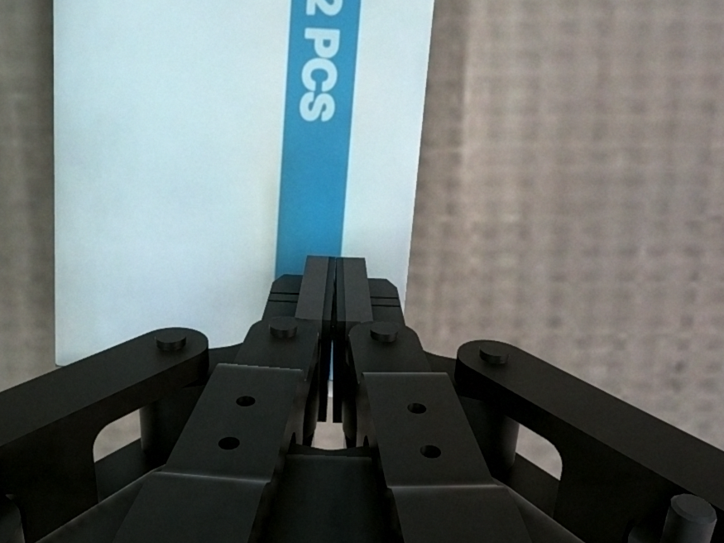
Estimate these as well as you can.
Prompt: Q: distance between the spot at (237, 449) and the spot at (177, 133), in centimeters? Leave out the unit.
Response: 11.8

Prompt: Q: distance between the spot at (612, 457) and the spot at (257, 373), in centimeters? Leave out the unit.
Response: 4.9

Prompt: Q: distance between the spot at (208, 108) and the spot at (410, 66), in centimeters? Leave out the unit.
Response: 5.4

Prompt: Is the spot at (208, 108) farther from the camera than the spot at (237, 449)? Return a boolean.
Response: true

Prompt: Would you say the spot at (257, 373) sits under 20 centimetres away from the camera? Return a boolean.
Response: true

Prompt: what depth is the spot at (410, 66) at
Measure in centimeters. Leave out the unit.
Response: 17.5

